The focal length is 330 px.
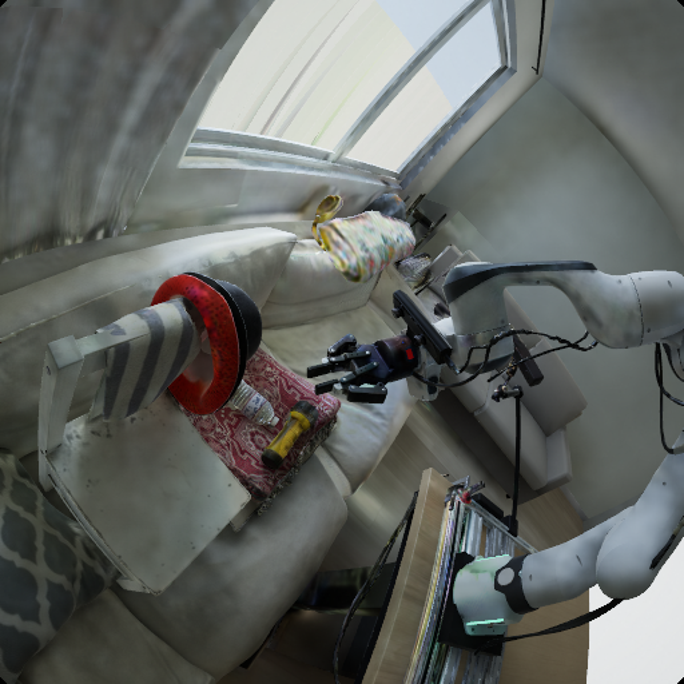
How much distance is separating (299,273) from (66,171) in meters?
0.776

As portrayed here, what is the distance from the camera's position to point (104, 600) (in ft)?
1.244

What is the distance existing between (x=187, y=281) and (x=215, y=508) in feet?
1.229

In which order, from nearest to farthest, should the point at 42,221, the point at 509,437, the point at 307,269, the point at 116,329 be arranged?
the point at 116,329 → the point at 42,221 → the point at 307,269 → the point at 509,437

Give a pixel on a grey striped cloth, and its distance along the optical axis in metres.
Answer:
(177, 338), 0.365 metres

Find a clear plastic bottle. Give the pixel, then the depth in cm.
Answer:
(250, 398), 80.3 cm

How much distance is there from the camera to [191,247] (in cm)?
67.1

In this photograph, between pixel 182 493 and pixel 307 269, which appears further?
pixel 307 269

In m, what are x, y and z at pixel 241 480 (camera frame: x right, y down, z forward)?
(-0.232, 0.318, 0.690)

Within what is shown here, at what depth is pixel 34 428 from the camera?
431mm

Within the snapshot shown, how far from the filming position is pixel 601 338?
1.226 ft

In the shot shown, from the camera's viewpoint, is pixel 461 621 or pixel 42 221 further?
pixel 42 221

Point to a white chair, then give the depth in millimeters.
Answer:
(127, 481), 400 millimeters

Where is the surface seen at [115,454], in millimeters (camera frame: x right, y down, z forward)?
(-353, 176, 409)

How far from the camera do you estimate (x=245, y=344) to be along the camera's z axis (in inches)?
17.17

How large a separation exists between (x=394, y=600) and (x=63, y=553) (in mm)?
602

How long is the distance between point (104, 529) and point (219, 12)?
32.58 inches

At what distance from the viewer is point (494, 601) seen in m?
0.417

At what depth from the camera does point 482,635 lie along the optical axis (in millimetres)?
435

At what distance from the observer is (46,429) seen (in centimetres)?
28.5
